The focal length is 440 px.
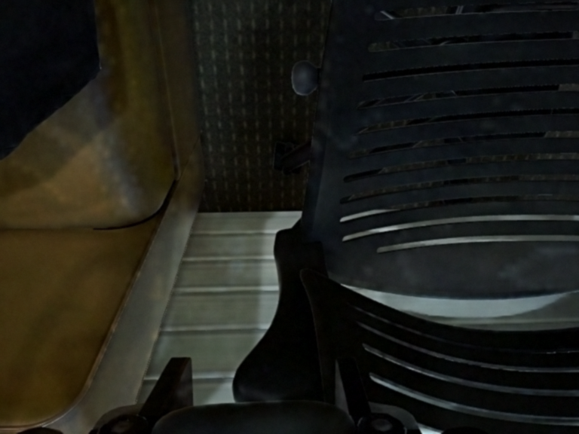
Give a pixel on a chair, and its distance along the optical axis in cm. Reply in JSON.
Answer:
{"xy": [511, 70], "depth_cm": 42.1}

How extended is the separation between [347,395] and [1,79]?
307mm

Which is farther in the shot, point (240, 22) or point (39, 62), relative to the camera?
point (240, 22)

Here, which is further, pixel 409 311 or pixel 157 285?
pixel 409 311

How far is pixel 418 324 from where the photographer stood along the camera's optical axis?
0.422 metres

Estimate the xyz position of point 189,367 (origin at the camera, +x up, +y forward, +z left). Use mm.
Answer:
(-52, 150, 34)

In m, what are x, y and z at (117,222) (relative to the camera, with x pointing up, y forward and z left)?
(-0.007, 0.511, 0.201)

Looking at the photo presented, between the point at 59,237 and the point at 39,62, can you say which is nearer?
the point at 39,62

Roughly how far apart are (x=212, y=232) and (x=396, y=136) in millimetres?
413

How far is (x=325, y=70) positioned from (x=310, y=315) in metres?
0.207

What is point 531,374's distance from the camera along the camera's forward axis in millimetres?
393

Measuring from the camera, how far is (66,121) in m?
0.439

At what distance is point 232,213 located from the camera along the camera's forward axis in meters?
0.811

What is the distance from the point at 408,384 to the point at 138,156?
36.2cm

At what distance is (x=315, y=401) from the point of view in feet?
0.346

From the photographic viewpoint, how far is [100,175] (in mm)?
475

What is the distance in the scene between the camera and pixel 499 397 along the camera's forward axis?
361 mm

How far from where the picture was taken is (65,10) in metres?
0.302
